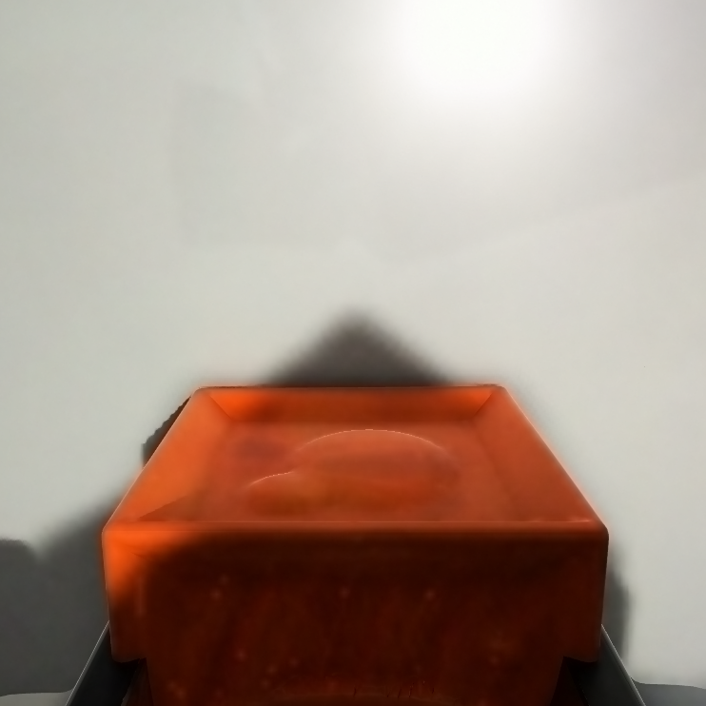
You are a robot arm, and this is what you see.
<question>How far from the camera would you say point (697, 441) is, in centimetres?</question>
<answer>I'd estimate 13.5 cm.</answer>
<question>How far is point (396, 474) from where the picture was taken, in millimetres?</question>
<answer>It's roughly 99 mm from the lens.</answer>
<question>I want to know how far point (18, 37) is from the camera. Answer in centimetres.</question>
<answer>About 11.7 cm.</answer>
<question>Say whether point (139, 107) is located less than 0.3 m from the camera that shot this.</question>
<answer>Yes.</answer>
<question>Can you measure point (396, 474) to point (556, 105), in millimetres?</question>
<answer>Roughly 65 mm in a straight line.</answer>
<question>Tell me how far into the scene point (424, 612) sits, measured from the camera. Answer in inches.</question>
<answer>I'd say 3.4 in.</answer>
